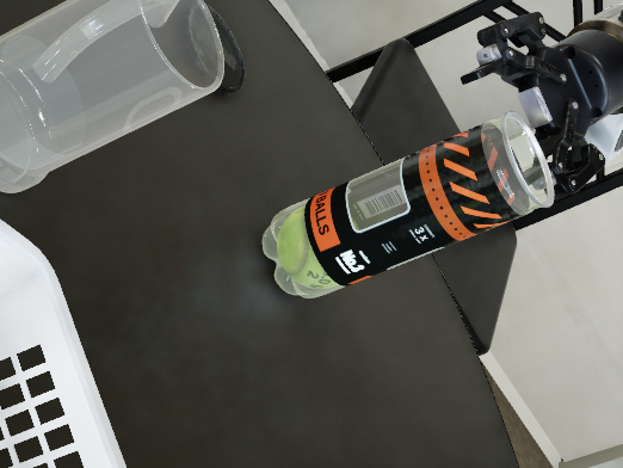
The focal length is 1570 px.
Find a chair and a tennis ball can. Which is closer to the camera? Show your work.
Chair: pixel (407, 93), depth ≈ 255.0 cm
Tennis ball can: pixel (430, 203), depth ≈ 113.7 cm
Comparison: 113.7 < 255.0
Closer to the camera: tennis ball can
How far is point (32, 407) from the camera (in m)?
0.767
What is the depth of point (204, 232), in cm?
114.6
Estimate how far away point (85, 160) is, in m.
1.044
